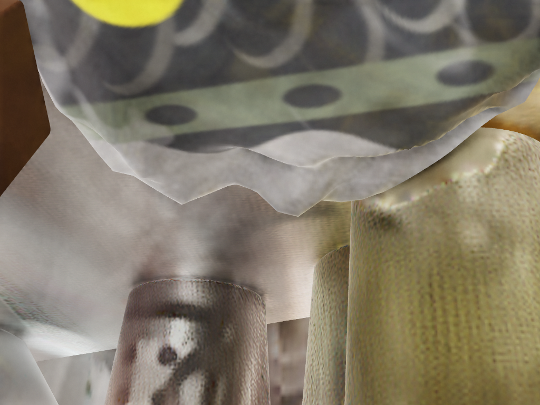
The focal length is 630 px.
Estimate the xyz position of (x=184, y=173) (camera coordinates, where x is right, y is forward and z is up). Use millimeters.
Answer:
(-18, 133, 6)

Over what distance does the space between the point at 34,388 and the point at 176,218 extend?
223 mm

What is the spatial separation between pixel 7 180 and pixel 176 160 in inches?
1.89

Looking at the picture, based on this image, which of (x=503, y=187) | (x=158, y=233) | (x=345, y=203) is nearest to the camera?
(x=503, y=187)

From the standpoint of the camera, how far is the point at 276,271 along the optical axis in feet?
0.921

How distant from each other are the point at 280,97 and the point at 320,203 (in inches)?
4.23

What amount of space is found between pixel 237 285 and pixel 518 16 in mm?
228

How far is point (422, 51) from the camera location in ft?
0.323

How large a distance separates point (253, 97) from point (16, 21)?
0.039m

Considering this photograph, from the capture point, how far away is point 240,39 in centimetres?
9.6

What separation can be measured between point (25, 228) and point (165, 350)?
8.0 cm

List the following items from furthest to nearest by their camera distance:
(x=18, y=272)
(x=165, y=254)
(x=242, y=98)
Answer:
(x=18, y=272) > (x=165, y=254) > (x=242, y=98)

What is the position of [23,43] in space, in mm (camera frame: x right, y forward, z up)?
(-34, 86, 22)

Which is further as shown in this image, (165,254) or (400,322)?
(165,254)

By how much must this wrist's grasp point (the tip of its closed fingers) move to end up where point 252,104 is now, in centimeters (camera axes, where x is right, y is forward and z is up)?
(-0.7, 0.9, -0.8)

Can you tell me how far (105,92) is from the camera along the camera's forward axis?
109 millimetres

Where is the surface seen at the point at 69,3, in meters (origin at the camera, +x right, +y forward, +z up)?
(-0.030, 0.096, 0.030)

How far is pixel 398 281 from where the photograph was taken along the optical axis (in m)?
0.149

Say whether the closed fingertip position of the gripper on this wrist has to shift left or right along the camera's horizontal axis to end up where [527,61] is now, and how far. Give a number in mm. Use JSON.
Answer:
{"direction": "right", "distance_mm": 37}

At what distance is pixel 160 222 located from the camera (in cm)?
23.3

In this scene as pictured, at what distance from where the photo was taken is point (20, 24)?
0.085m

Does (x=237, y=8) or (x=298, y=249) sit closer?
(x=237, y=8)

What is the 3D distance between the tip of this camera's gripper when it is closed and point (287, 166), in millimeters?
40

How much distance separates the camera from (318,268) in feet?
0.836

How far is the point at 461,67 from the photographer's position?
4.02 inches

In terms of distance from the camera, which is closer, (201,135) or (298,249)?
(201,135)
